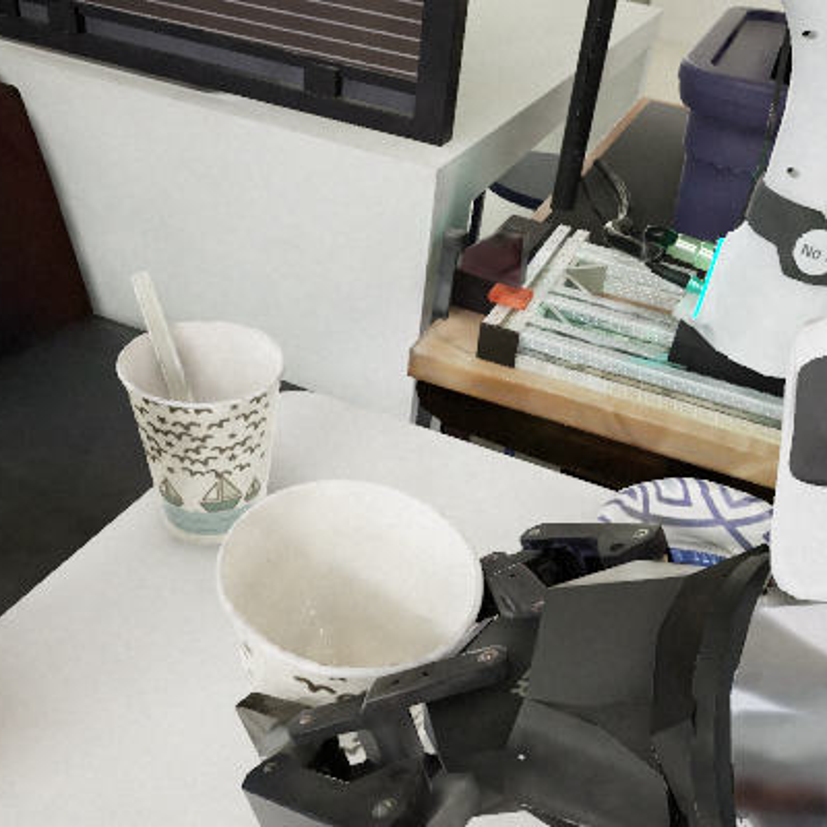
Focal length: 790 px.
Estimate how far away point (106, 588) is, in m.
0.445
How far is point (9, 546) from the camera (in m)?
0.773
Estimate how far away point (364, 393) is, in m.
1.035
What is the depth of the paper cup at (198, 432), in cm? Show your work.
Real span ≈ 7.7 cm
Opposite edges: (144, 450), (276, 408)
Span in pixels = √((276 − 144)² + (450 − 408)²) = 139 px
Distance = focal length × real span / span in pixels = 790 × 7.7 / 139 = 43.8 cm
